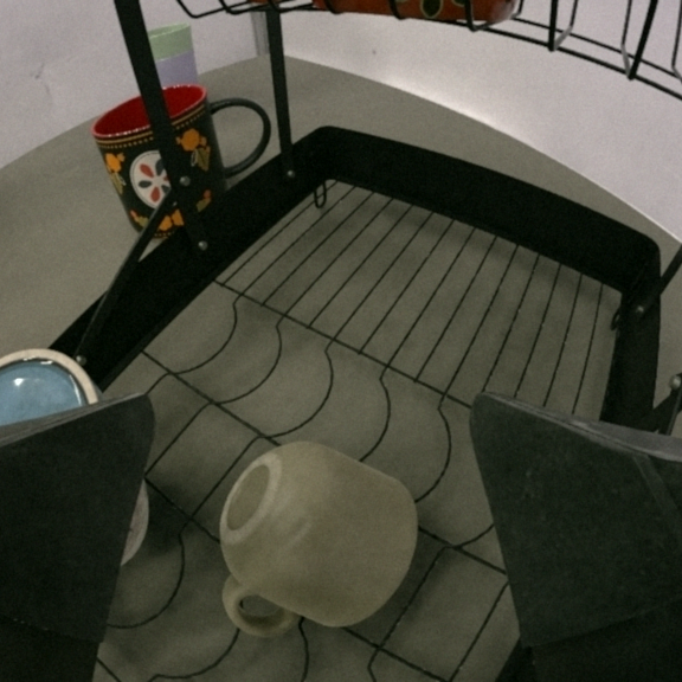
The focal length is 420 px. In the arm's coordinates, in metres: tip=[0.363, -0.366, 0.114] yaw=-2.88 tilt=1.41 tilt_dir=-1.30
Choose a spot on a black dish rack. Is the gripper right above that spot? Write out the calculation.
Black dish rack: pixel (315, 160)
Spot straight below the gripper: (323, 459)
Error right in the picture ≈ -0.005 m
Error up in the picture ≈ 0.262 m
Picture right, in the arm's axes = (cos(yaw), sin(yaw)) = (cos(-2.88), sin(-2.88)) = (-0.966, -0.259)
Picture up, in the arm's axes = (-sin(yaw), cos(yaw)) = (0.259, -0.966)
Move = error right × picture right + error up × picture up = -0.005 × (-0.966, -0.259) + 0.262 × (0.259, -0.966) = (0.073, -0.252) m
Goal = tip + move = (0.363, -0.366) + (0.073, -0.252) = (0.436, -0.618) m
Length of the move = √(0.073² + (-0.252)²) = 0.262 m
Lined up (within 0.02 m)? 0.262 ≥ 0.02, so no
